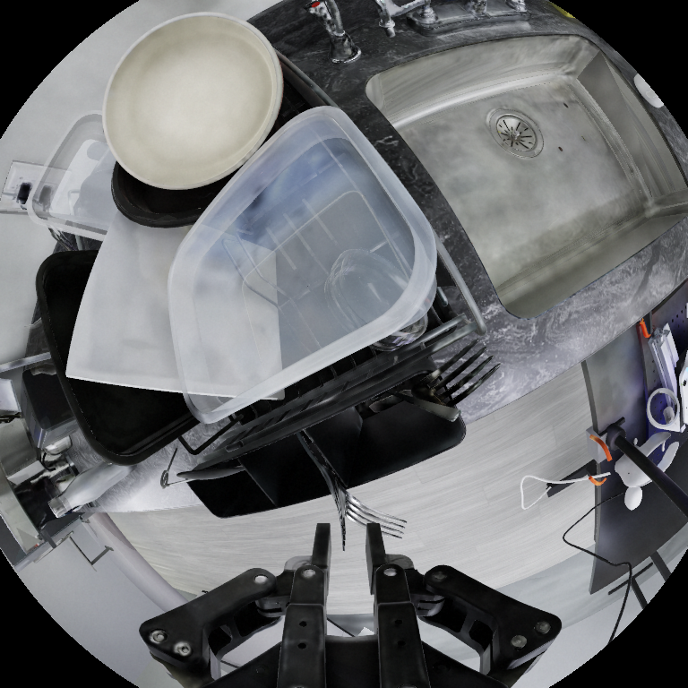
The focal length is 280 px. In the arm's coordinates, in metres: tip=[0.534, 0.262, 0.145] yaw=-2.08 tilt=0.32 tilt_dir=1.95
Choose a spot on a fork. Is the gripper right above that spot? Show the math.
Fork: at (333, 491)
Spot straight below the gripper: (378, 422)
Offset right in the image: about -0.021 m
Offset up in the image: about -0.009 m
Image right, in the arm's axes = (cos(yaw), sin(yaw)) = (cos(-2.08), sin(-2.08)) = (-0.487, -0.873)
Image up, in the arm's axes = (-sin(yaw), cos(yaw)) = (0.873, -0.487)
Move = offset right * image right + offset up * image up = -0.021 * (-0.487, -0.873) + (-0.009) * (0.873, -0.487) = (0.002, 0.023) m
Goal = tip + move = (0.534, 0.262) + (0.002, 0.023) = (0.536, 0.285) m
Distance to move = sqrt(0.002^2 + 0.023^2) = 0.023 m
Lined up (within 0.02 m)? 0.023 >= 0.02, so no
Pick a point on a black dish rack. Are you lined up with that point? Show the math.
Black dish rack: at (442, 313)
Spot straight below the gripper: (378, 422)
Offset right in the image: about 0.063 m
Offset up in the image: about 0.101 m
Image right, in the arm's axes = (cos(yaw), sin(yaw)) = (cos(-2.08), sin(-2.08)) = (-0.487, -0.873)
Image up, in the arm's axes = (-sin(yaw), cos(yaw)) = (0.873, -0.487)
Move = offset right * image right + offset up * image up = 0.063 * (-0.487, -0.873) + 0.101 * (0.873, -0.487) = (0.057, -0.104) m
Goal = tip + move = (0.534, 0.262) + (0.057, -0.104) = (0.591, 0.158) m
Distance to move = sqrt(0.057^2 + (-0.104)^2) = 0.119 m
Lined up (within 0.02 m)? 0.119 >= 0.02, so no
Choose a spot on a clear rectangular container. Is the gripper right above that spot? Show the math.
Clear rectangular container: at (377, 259)
Spot straight below the gripper: (378, 422)
Offset right in the image: about 0.003 m
Offset up in the image: about 0.144 m
Image right, in the arm's axes = (cos(yaw), sin(yaw)) = (cos(-2.08), sin(-2.08)) = (-0.487, -0.873)
Image up, in the arm's axes = (-sin(yaw), cos(yaw)) = (0.873, -0.487)
Move = offset right * image right + offset up * image up = 0.003 * (-0.487, -0.873) + 0.144 * (0.873, -0.487) = (0.124, -0.073) m
Goal = tip + move = (0.534, 0.262) + (0.124, -0.073) = (0.658, 0.189) m
Distance to move = sqrt(0.124^2 + (-0.073)^2) = 0.144 m
Lined up (within 0.02 m)? 0.144 >= 0.02, so no
